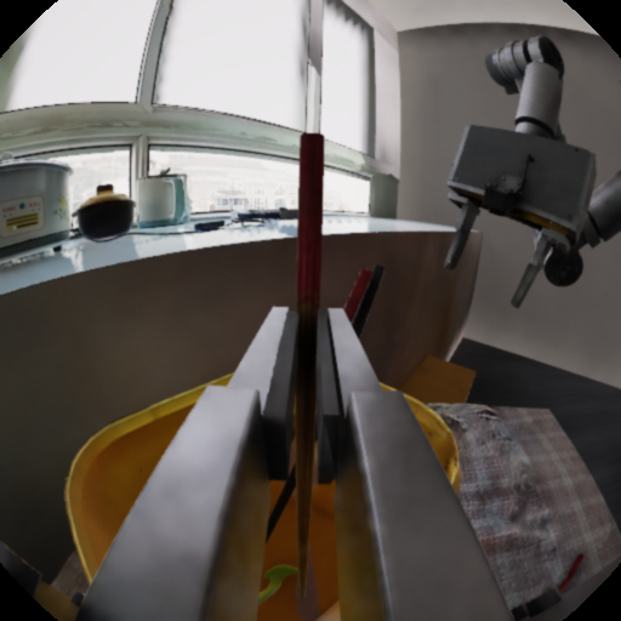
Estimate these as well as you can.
How far from the camera would you say the red end wooden chopstick located at column 307, row 392 is? No need to be exact.
The depth is 7 cm.

Out of point column 564, row 437 and point column 540, row 158, which one is the farther away?
Farther: point column 564, row 437

what depth is point column 460, row 445 at
No need to be exact.
Its depth is about 23 cm.

For this image, determine the depth of point column 556, row 495. No need to be exact.
Its depth is about 15 cm.

Estimate depth: point column 541, row 178. No need to be exact.
About 17 cm.

Is the distance from the camera to point column 6, row 248 smaller than the distance from the camera to point column 580, row 271?
Yep

